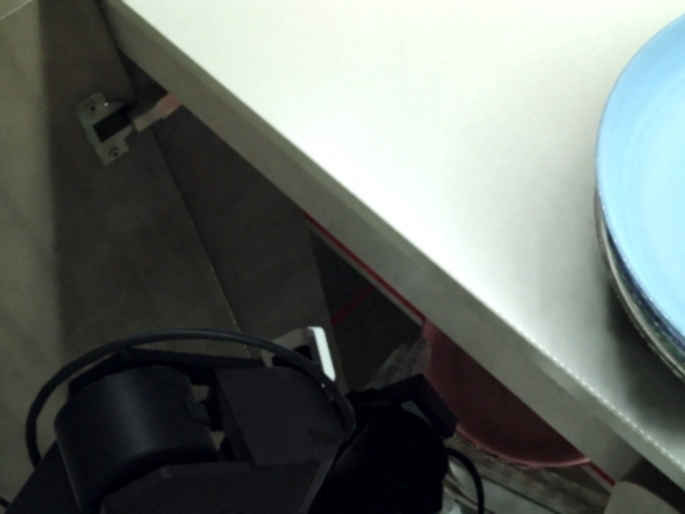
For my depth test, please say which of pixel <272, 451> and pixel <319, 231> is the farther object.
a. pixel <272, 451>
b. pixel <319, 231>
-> b
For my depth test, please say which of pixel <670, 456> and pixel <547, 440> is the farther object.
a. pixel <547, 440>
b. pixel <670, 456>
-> a
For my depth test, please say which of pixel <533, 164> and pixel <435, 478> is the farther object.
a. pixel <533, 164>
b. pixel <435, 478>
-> b
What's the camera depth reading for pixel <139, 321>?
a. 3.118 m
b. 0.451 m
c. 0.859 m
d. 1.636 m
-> c
